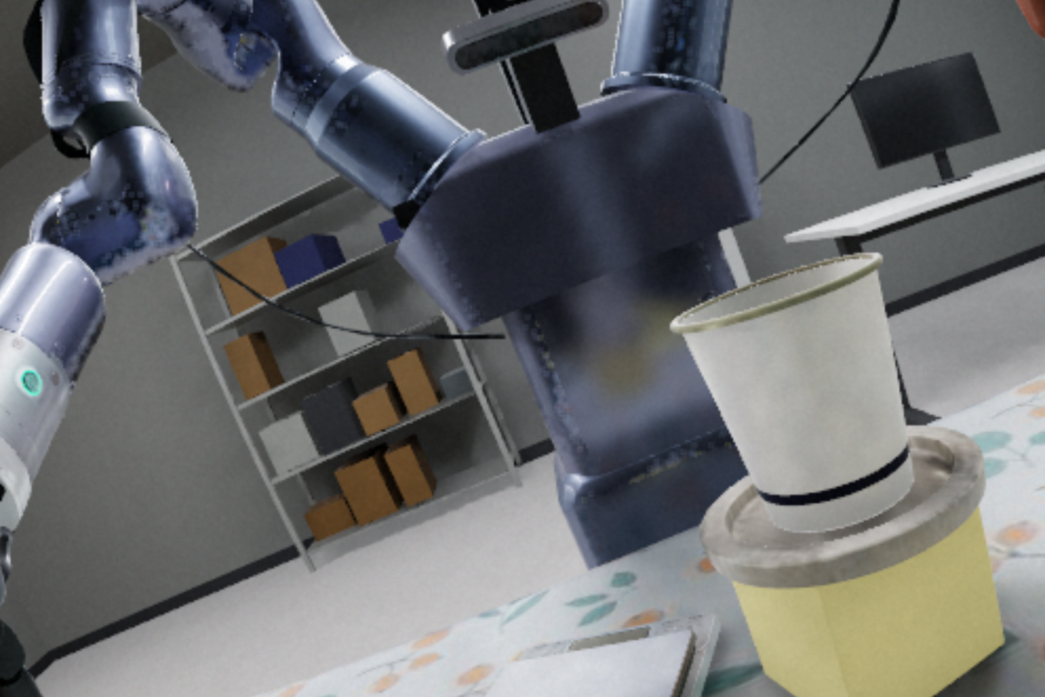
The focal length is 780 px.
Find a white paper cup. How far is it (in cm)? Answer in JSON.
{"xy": [835, 460], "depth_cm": 23.2}
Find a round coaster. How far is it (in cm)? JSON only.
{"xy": [833, 556], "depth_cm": 21.8}
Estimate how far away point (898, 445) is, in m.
0.239
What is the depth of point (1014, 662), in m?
0.247
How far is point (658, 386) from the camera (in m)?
0.634
